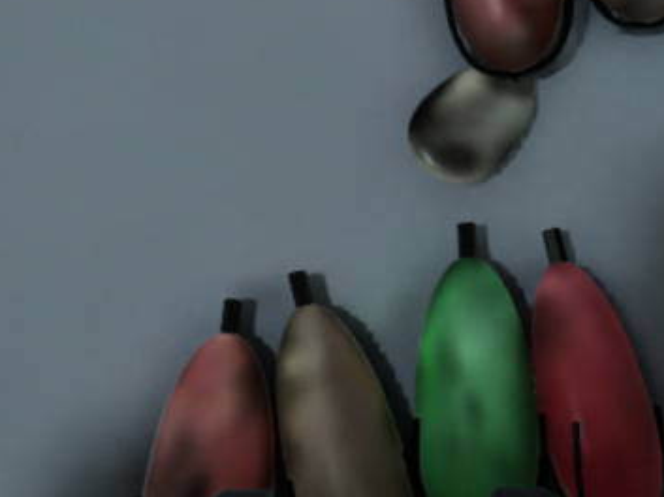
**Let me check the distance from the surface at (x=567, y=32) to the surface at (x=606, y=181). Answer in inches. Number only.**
0.7

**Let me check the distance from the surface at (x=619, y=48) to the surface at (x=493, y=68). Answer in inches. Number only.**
0.7

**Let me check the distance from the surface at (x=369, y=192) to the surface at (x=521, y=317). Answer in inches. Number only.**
0.9

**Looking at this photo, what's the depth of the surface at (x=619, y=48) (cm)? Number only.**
17.5

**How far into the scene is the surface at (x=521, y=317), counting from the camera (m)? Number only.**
0.169

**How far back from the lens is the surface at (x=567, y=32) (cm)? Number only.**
16.8

